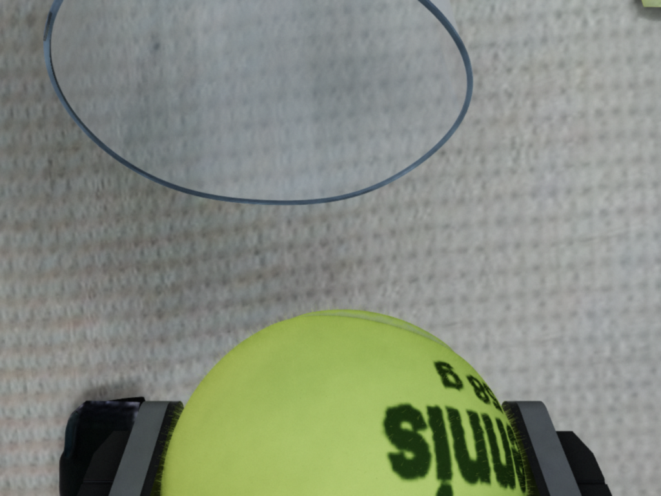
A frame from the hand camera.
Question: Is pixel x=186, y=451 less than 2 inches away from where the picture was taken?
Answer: No.

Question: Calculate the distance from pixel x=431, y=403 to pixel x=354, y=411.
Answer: 0.5 inches.

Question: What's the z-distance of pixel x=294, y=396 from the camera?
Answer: 3.5 inches.

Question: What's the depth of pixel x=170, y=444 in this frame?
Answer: 4.0 inches.

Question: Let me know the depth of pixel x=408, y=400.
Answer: 3.5 inches.

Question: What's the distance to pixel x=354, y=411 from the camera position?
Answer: 3.3 inches.

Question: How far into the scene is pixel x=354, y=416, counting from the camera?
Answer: 3.3 inches.

